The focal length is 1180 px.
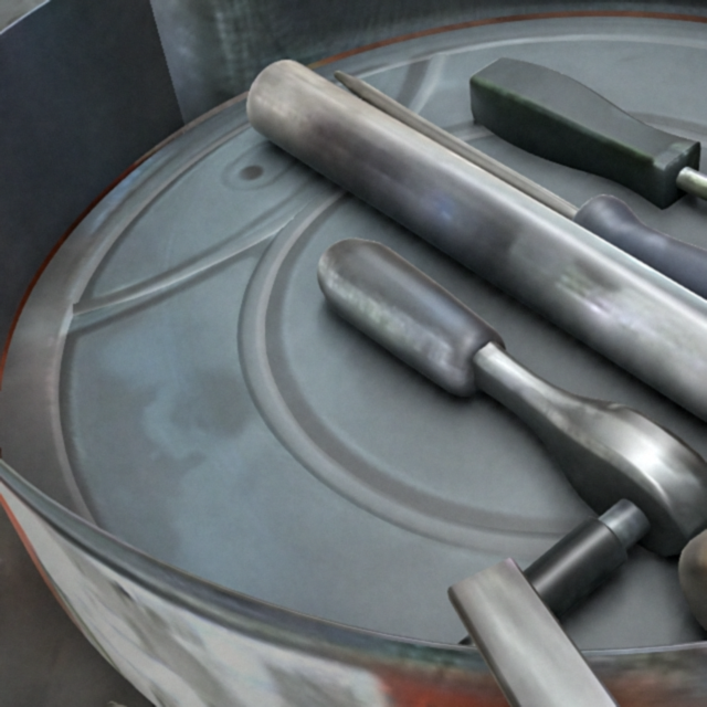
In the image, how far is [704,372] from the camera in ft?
0.895

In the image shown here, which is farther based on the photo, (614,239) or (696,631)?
(614,239)

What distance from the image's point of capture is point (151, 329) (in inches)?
13.39

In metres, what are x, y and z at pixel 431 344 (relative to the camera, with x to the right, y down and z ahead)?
(0.020, -0.002, 0.296)

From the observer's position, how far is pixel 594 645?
0.249m

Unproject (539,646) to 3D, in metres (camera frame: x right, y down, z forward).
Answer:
(0.022, 0.035, 0.139)

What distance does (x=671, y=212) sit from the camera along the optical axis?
0.347 meters

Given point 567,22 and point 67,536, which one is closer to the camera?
point 67,536

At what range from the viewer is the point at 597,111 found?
360 millimetres

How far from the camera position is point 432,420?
0.300 meters

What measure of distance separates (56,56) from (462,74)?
0.471 ft

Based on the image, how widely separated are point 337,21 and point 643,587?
0.821ft

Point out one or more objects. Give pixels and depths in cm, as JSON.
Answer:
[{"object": "steel ratchet", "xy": [626, 474], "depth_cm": 25.2}, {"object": "steel hammer", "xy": [579, 273], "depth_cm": 29.8}, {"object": "dark handled screwdriver", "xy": [568, 118], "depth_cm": 35.8}]

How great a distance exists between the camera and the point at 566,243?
0.999 feet

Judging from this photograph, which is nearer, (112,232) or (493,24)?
(112,232)

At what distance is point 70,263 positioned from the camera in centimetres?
36.7

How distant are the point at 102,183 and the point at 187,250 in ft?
0.151

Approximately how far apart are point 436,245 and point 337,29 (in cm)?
12.9
